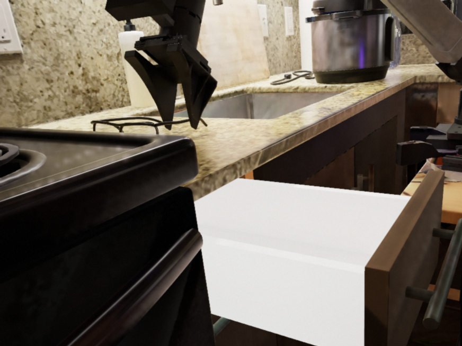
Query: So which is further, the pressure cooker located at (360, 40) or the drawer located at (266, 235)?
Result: the pressure cooker
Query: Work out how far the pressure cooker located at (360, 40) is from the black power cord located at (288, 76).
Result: 39.0 centimeters
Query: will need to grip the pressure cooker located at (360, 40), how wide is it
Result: 24.0 centimeters
